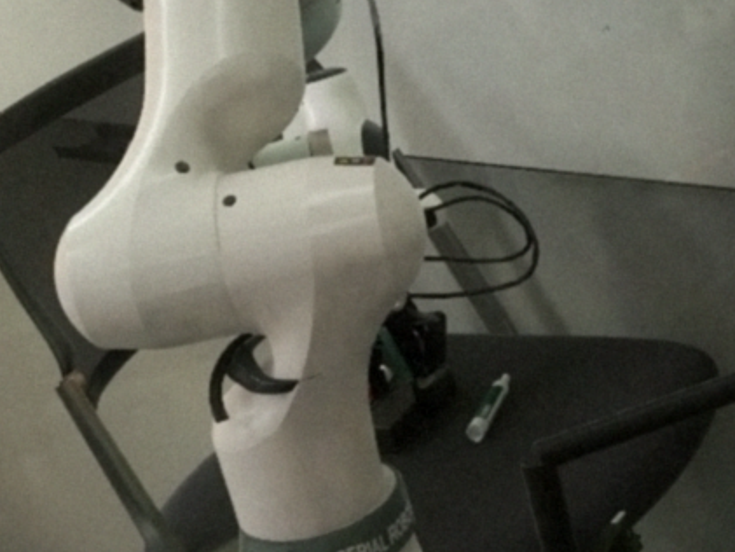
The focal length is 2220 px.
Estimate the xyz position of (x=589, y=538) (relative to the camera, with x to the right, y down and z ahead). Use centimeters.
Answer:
(20.0, 23.7, 200.5)

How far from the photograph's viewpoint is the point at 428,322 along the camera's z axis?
2141 millimetres

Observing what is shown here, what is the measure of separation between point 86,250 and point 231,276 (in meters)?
0.102

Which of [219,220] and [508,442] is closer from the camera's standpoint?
[219,220]

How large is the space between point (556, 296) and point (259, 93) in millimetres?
994

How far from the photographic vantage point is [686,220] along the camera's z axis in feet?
7.348

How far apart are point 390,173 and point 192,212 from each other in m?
0.131

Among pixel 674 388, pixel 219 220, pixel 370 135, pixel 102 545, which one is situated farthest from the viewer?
pixel 102 545

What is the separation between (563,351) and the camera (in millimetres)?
2266

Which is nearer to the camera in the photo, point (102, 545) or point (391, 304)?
point (391, 304)

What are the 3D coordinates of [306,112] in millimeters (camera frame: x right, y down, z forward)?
(-57, -151, 2051)

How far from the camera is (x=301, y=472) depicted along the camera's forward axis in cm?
148.8

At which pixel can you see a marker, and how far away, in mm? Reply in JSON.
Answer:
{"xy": [489, 406], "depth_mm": 2175}

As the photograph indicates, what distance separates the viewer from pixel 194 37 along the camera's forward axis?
4.923 ft

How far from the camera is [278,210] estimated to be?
143.1cm

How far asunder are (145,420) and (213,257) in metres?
1.864

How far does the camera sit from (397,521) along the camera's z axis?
60.27 inches

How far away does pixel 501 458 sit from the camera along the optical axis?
2.106m
